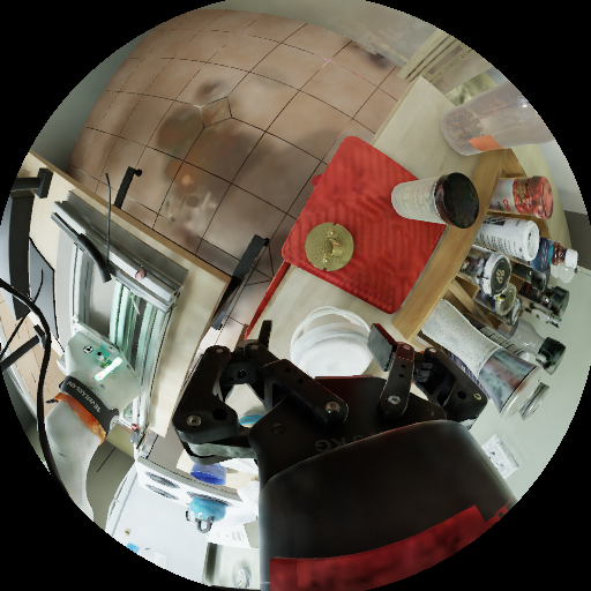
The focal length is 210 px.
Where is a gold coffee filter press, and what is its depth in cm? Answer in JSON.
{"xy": [338, 248], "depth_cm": 20.9}
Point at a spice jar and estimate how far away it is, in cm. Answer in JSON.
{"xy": [505, 194], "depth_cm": 15.6}
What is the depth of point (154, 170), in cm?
92.0
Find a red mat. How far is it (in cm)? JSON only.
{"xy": [378, 239], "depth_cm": 23.9}
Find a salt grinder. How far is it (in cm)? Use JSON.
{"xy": [443, 323], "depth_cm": 23.0}
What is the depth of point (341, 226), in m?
0.23
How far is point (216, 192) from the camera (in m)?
1.00
